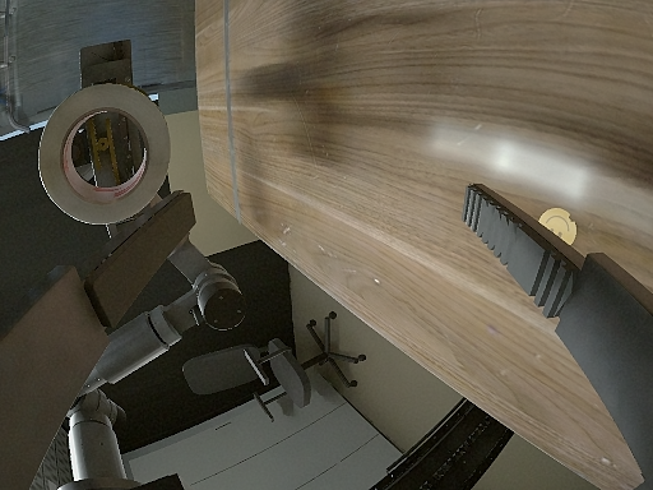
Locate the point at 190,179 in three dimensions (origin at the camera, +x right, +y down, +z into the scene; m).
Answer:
(-0.824, -0.398, 1.735)

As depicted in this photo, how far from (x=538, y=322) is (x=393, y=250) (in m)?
0.14

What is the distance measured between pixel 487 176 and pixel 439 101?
0.06 meters

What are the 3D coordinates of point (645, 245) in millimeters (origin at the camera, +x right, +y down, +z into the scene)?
(171, 0, 103)

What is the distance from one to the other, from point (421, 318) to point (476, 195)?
7.93 inches

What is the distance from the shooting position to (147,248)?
69 millimetres

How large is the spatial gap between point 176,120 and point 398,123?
171.9 cm

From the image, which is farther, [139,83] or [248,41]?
[139,83]

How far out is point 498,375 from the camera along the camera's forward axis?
0.21 m

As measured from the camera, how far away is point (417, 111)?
0.21 meters

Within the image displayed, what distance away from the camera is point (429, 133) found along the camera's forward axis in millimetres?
205

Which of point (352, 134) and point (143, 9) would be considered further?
point (143, 9)

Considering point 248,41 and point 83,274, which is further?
point 248,41

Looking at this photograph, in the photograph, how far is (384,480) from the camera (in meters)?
0.44

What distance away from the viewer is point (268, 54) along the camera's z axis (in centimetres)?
34.0

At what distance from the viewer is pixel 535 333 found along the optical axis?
17.6cm

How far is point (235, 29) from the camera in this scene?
1.290 feet
